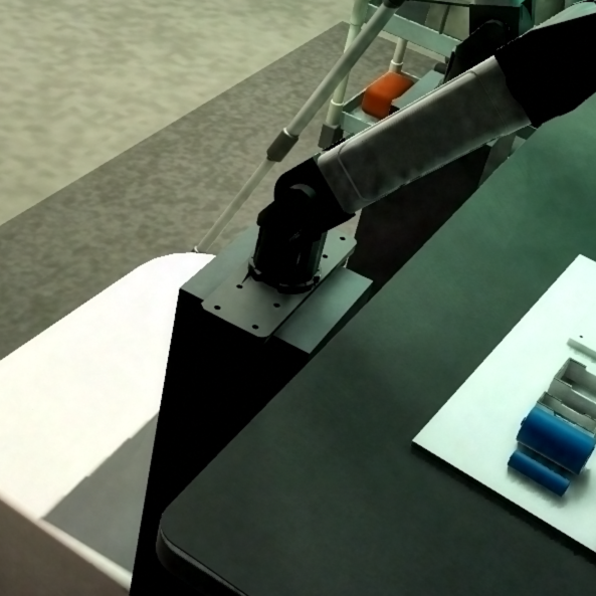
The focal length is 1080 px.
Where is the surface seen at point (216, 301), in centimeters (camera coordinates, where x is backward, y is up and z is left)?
(-97.6, -0.3, 7.4)

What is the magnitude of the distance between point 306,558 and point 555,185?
26.44 inches

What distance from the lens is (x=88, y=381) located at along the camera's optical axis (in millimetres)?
1566

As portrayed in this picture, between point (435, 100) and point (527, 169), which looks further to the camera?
point (527, 169)

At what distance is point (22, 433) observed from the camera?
1.46m

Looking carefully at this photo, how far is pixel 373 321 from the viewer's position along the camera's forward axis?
102.1cm

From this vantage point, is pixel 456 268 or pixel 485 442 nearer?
pixel 485 442

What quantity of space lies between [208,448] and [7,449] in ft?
1.49

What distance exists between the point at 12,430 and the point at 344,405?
2.282 feet

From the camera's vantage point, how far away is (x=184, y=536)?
782mm

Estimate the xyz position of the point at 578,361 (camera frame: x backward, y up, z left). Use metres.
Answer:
(-1.024, -0.059, -0.263)

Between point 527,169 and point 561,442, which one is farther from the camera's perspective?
point 527,169

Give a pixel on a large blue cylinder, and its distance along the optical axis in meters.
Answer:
[546,438], 0.893 meters

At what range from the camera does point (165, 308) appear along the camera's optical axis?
1728 millimetres

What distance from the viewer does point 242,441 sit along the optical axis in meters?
0.87

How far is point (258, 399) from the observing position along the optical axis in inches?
40.50

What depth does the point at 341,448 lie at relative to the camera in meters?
0.88

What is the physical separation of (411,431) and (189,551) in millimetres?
234
